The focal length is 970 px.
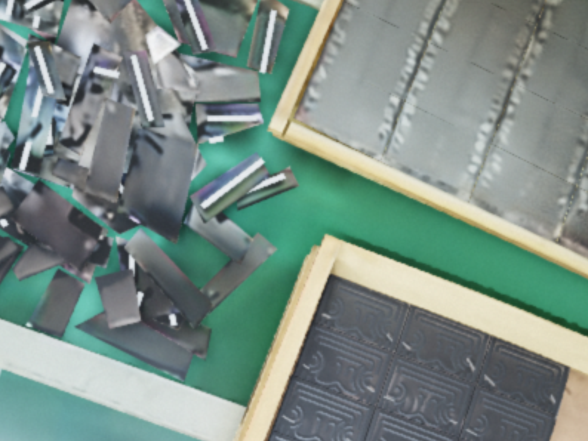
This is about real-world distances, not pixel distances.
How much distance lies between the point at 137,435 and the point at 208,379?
0.082 m

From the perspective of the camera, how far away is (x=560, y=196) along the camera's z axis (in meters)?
0.966

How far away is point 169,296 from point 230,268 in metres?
0.064

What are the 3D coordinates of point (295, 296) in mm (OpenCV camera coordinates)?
(1, 70, 891)

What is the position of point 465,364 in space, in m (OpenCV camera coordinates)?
(0.157, 0.132, 0.883)

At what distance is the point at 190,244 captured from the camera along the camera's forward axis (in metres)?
0.936

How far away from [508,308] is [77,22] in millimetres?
504

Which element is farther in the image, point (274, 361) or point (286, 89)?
point (286, 89)

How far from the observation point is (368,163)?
0.947 meters

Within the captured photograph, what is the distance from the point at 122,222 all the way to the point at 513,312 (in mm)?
377

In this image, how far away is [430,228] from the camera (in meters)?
0.959

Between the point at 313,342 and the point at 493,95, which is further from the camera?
the point at 493,95

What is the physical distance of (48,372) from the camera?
0.890 m

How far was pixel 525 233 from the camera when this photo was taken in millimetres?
949

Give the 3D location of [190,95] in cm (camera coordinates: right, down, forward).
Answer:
(-10.3, -12.4, 96.2)

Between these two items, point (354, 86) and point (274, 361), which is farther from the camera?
point (354, 86)

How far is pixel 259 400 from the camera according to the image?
2.764 ft

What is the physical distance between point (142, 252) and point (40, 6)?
0.876 ft

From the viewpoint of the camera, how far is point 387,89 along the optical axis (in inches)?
38.10

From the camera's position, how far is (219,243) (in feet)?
3.066

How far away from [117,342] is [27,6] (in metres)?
0.344

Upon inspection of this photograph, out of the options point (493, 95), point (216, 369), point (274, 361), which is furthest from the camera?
point (493, 95)

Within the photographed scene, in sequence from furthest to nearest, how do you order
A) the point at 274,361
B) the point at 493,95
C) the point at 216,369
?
1. the point at 493,95
2. the point at 216,369
3. the point at 274,361
